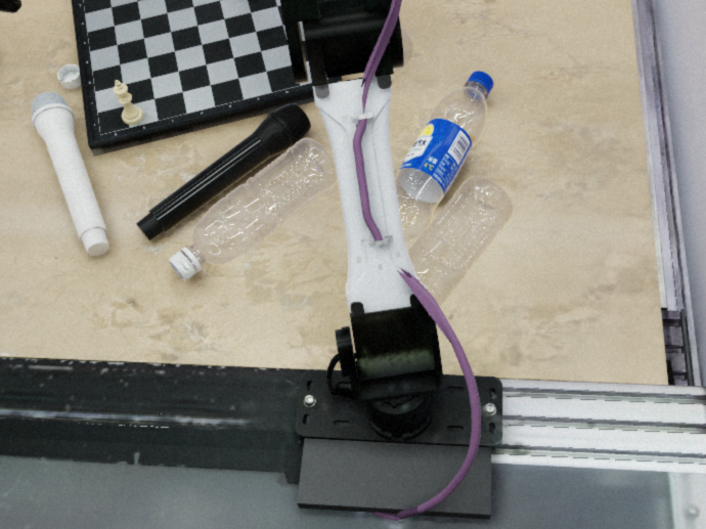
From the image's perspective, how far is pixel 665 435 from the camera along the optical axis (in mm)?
875

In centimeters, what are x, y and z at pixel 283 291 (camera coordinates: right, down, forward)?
(-7.5, 2.9, 99.9)

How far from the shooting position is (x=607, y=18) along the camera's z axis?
1.158 m

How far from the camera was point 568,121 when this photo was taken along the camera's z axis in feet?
3.548

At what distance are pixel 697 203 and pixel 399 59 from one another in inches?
16.53

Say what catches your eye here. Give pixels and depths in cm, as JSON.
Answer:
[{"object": "white microphone", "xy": [56, 121], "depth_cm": 109.8}, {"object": "black microphone", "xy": [294, 125], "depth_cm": 106.3}]

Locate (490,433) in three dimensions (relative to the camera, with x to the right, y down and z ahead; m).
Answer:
(0.130, 0.160, 0.867)

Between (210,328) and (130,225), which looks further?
(130,225)

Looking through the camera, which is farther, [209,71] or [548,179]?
[209,71]

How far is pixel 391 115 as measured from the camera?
1110mm

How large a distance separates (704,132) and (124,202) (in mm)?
652

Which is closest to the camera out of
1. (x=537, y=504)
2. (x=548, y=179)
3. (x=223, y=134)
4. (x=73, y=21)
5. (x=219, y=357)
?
(x=537, y=504)

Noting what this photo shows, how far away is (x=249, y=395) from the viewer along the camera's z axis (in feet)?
3.071

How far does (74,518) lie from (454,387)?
388 mm

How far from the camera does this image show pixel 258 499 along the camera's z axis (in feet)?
2.875

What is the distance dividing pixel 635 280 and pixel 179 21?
0.661 meters

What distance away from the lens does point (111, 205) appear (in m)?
1.080

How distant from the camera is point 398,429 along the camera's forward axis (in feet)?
2.804
